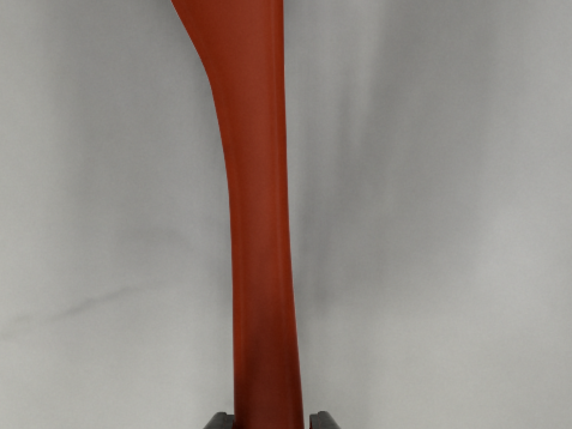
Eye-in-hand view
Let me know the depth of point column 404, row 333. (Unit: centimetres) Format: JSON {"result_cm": 17.0}
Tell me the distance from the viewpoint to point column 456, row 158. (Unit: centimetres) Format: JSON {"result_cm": 15.2}
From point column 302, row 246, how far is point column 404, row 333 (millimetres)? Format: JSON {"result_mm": 27}
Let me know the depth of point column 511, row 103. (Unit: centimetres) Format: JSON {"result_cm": 14.8}
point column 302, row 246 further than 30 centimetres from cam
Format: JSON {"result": false}
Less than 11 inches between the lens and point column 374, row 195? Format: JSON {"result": true}
